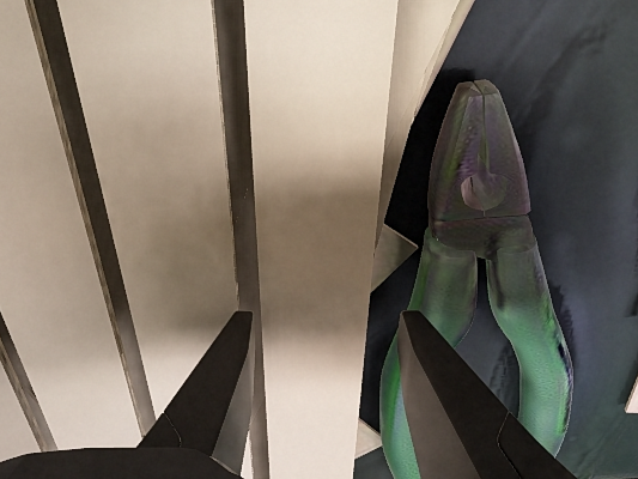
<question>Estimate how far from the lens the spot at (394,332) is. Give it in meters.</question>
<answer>0.175</answer>
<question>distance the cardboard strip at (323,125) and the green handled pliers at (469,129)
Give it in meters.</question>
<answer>0.032</answer>
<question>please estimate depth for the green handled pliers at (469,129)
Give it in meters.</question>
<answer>0.121</answer>
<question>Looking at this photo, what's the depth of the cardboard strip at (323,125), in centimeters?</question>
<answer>11.2</answer>
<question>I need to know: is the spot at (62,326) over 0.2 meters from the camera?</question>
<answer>No.</answer>
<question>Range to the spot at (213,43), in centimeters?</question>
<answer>10.2</answer>
